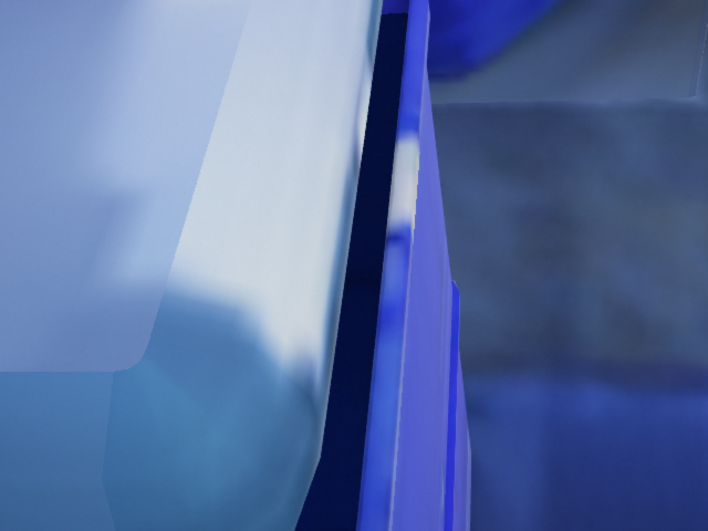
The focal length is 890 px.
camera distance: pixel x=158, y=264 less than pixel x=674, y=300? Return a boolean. True
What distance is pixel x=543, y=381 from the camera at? ~1.27 metres.
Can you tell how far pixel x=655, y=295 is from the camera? ~1.33 metres.
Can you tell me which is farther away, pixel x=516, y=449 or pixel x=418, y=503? Pixel x=516, y=449.
